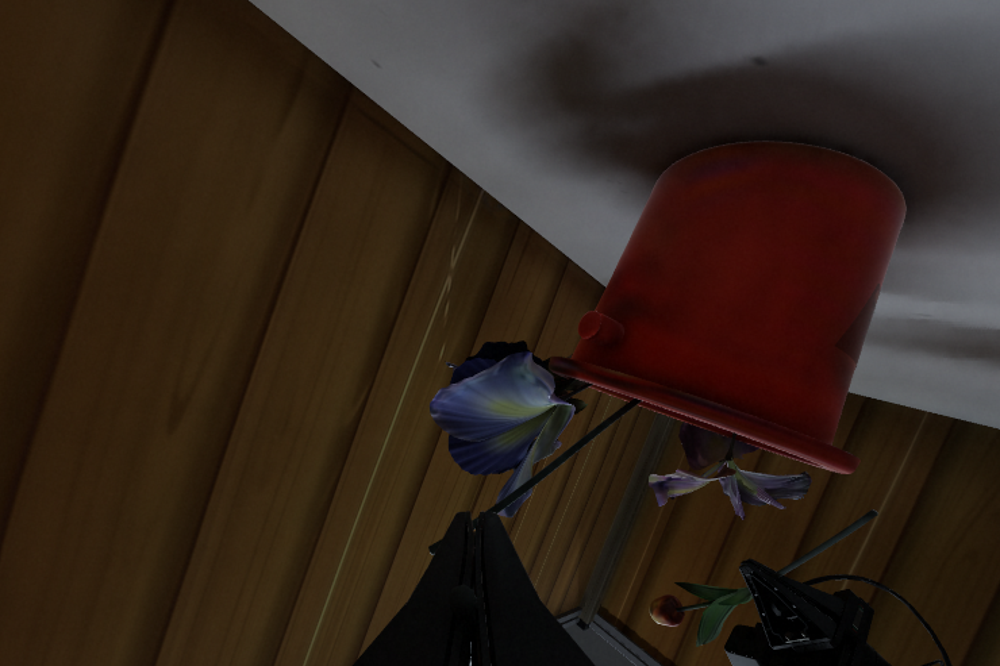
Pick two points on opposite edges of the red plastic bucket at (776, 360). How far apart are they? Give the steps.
Actual size: about 15.9 cm
Opposite edges: (699, 426), (794, 143)
Size in pixels = sqrt((794 - 699)^2 + (426 - 143)^2) = 299 px
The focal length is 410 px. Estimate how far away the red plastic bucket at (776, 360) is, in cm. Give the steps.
Depth = focal length * actual size / size in pixels = 410 * 15.9 / 299 = 21.8 cm
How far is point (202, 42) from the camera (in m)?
0.281
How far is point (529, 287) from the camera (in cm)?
56.0
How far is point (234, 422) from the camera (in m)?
0.365
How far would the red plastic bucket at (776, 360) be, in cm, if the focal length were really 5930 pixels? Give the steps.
Depth = focal length * actual size / size in pixels = 5930 * 15.9 / 299 = 315.3 cm
